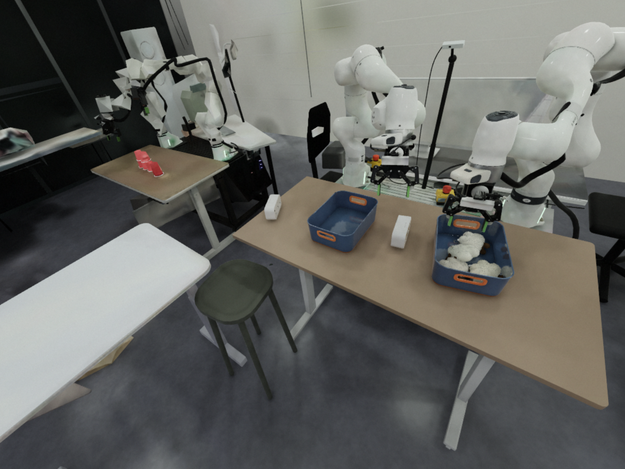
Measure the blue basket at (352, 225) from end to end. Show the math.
Actual size ≈ 21.5 cm
Endpoints: (323, 203), (363, 234)
Apparent size = √((363 - 323)² + (234 - 203)²) = 51 px
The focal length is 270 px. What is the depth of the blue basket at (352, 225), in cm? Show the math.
Distance from the camera = focal length × actual size / apparent size = 270 × 21.5 / 51 = 113.8 cm
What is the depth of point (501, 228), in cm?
90.1
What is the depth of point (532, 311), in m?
0.755
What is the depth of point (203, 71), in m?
1.942
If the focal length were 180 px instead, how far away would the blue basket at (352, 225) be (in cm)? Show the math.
Distance from the camera = focal length × actual size / apparent size = 180 × 21.5 / 51 = 75.9 cm
